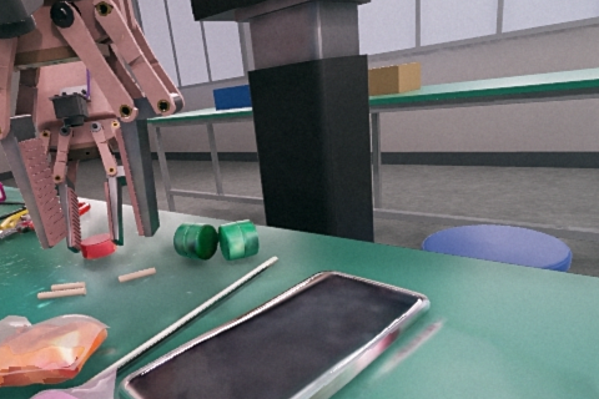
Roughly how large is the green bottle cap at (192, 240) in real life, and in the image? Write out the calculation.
True span ≈ 3.9 cm
Edges: (173, 239), (218, 243)
Span in the image = √((218 − 173)² + (243 − 239)²) = 45 px
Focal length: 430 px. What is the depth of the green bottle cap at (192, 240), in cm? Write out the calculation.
Depth = focal length × true span / span in the image = 430 × 3.9 / 45 = 37.3 cm
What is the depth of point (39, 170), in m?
0.230
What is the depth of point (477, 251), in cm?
99.9
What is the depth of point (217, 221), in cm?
48.8
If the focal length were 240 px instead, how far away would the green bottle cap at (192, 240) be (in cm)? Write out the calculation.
Depth = focal length × true span / span in the image = 240 × 3.9 / 45 = 20.8 cm
